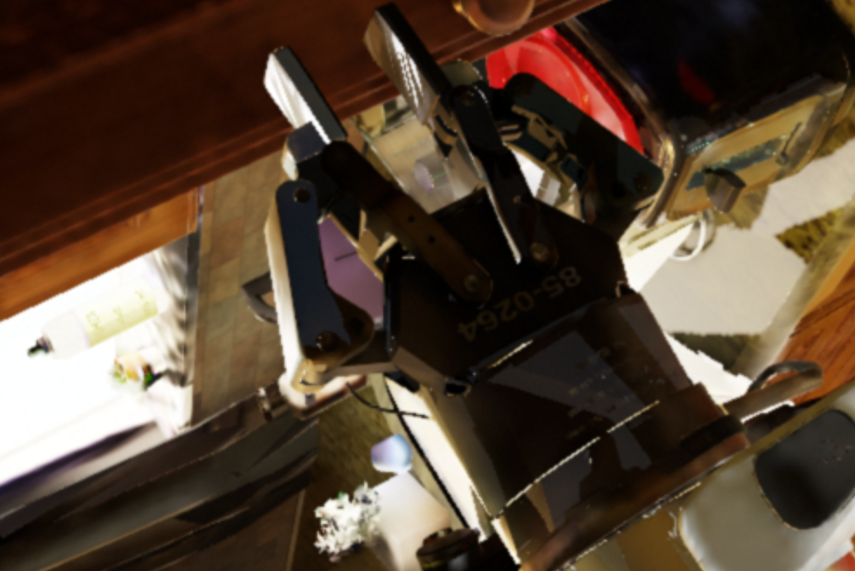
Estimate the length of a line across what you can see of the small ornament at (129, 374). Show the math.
Actual size ≈ 8.6 cm
Opposite edges: (114, 389), (157, 350)
Size in the image = √((157 − 114)² + (389 − 350)²) = 58 px
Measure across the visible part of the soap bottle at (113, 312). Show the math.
Actual size ≈ 20.7 cm
Opposite edges: (28, 355), (162, 288)
Size in the image = √((162 − 28)² + (355 − 288)²) = 150 px
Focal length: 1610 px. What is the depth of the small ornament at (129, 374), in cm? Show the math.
Depth = focal length × actual size ÷ size in the image = 1610 × 8.6 ÷ 58 = 238.7 cm
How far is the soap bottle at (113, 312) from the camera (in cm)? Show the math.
Depth = focal length × actual size ÷ size in the image = 1610 × 20.7 ÷ 150 = 222.2 cm
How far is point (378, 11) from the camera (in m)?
0.530
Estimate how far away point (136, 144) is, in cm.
53.9
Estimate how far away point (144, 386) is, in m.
2.402
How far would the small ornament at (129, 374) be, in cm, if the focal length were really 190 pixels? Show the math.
Depth = focal length × actual size ÷ size in the image = 190 × 8.6 ÷ 58 = 28.2 cm
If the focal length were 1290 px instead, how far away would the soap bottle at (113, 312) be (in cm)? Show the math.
Depth = focal length × actual size ÷ size in the image = 1290 × 20.7 ÷ 150 = 178.0 cm
